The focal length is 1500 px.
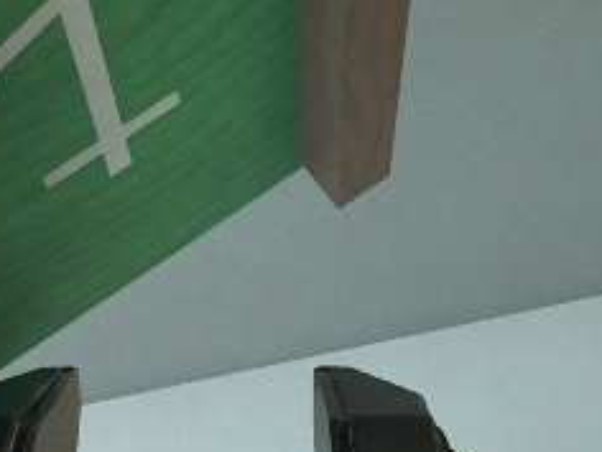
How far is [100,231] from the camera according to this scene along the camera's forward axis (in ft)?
0.81

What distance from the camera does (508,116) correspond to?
1151 mm

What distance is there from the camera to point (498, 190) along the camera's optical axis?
117.9cm

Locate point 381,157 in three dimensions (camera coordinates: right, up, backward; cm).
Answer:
(1.4, 1.2, -26.7)

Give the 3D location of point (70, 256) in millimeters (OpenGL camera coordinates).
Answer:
(-38, -5, -248)

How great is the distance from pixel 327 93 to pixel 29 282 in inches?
2.27

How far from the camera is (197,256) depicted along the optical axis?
1.16m

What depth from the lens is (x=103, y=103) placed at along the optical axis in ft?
0.70

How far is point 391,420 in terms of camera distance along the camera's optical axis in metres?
0.13

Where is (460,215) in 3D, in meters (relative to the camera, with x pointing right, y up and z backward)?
(0.125, 0.008, -1.184)

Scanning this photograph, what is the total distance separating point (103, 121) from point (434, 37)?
3.046 feet

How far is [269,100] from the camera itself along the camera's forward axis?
24.9 cm

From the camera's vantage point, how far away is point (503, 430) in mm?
1185

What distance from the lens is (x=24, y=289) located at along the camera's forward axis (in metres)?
0.25
